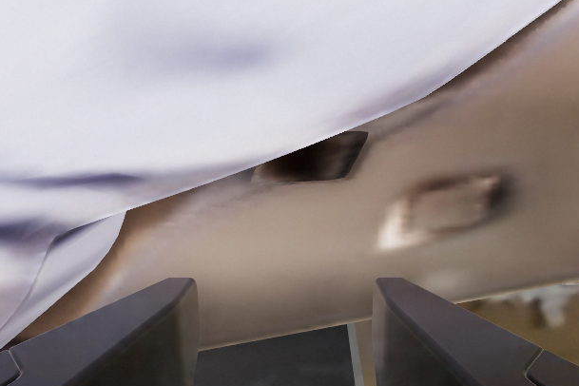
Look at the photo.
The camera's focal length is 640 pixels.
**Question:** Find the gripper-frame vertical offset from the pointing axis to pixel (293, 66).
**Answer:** 3.4cm up

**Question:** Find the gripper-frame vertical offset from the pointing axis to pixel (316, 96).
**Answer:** 2.9cm up

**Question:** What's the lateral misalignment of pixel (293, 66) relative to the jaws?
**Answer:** 0.1cm to the right

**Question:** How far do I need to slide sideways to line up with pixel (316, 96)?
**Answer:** 0.5cm to the right

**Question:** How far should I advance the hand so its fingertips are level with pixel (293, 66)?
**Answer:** 1.8cm

